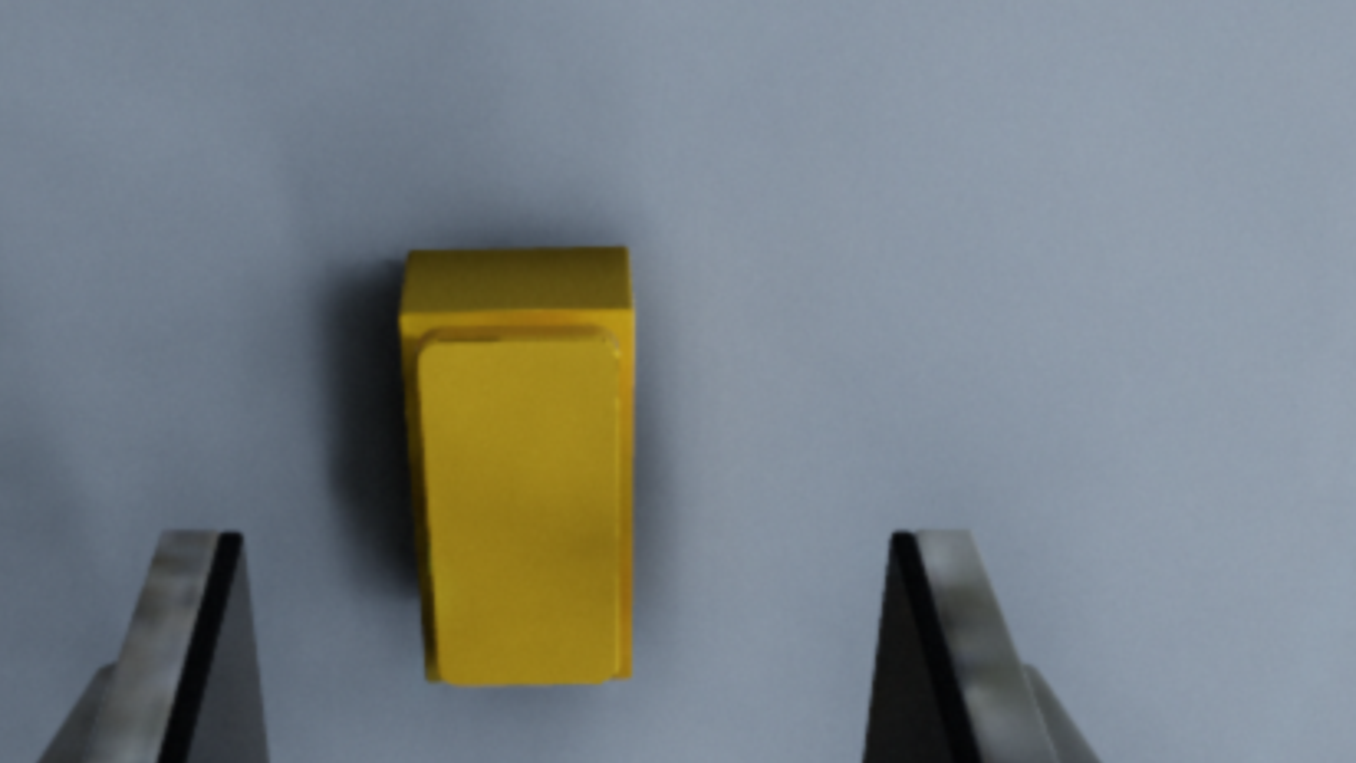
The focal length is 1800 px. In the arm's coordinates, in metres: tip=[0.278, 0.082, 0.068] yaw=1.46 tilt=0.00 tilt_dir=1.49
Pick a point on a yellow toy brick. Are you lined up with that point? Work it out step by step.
Yellow toy brick: at (498, 346)
Where the gripper would land: (564, 541)
Error right in the image: about -0.005 m
Error up in the image: about 0.016 m
Image right, in the arm's axes = (cos(yaw), sin(yaw)) = (cos(1.46), sin(1.46)) = (0.111, 0.994)
Image up, in the arm's axes = (-sin(yaw), cos(yaw)) = (-0.994, 0.111)
Move = error right * image right + error up * image up = -0.005 * (0.111, 0.994) + 0.016 * (-0.994, 0.111) = (-0.016, -0.003) m
New position = tip + move = (0.278, 0.082) + (-0.016, -0.003) = (0.262, 0.079) m
Distance to move = sqrt((-0.016)^2 + (-0.003)^2) = 0.016 m
Lined up (within 0.02 m)? 0.016 < 0.02, so yes
